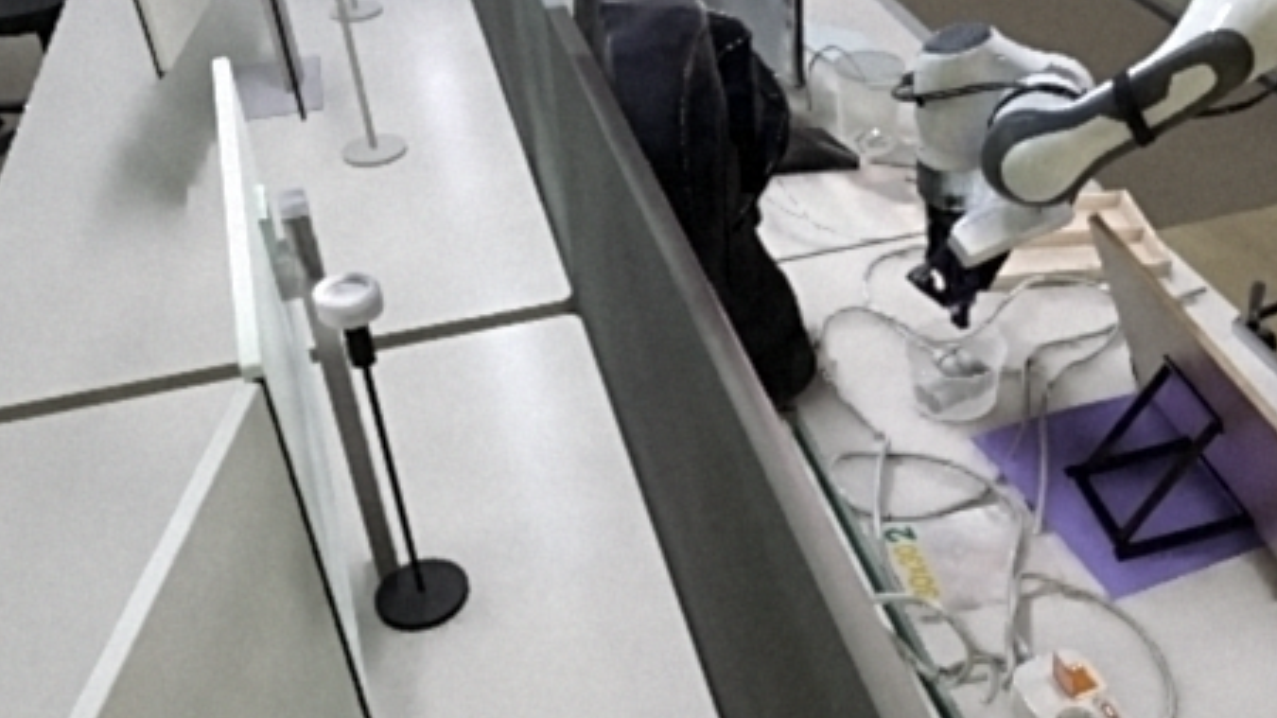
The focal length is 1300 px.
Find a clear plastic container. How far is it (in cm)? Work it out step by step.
Pixel: (855, 106)
Edge pixels: (869, 51), (869, 155)
Apparent size = 155 - 51 = 104 px
True size ≈ 16.0 cm
Distance = focal length × true size / apparent size = 1300 × 16.0 / 104 = 200.0 cm
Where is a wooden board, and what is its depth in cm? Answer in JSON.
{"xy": [1170, 353], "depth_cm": 131.0}
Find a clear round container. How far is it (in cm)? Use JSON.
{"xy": [926, 378], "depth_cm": 144.7}
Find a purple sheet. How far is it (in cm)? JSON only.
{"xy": [1074, 526], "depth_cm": 132.8}
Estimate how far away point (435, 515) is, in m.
1.360
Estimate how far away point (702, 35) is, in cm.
127.4
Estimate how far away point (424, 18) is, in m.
2.529
